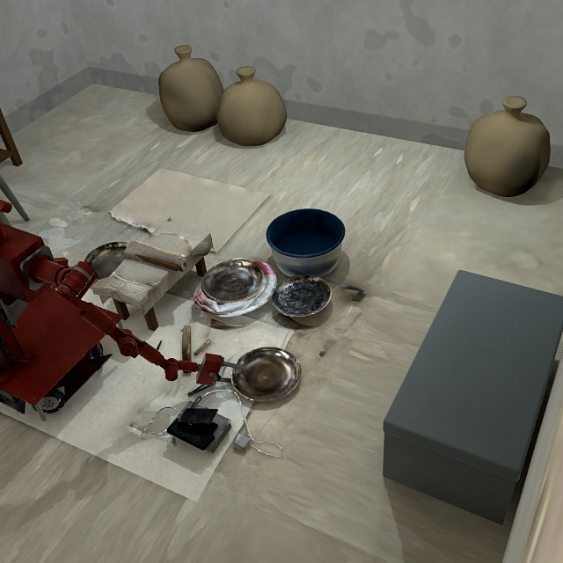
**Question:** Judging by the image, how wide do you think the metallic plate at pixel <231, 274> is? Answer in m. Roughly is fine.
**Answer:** 0.3

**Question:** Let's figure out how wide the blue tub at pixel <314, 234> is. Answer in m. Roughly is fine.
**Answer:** 0.4

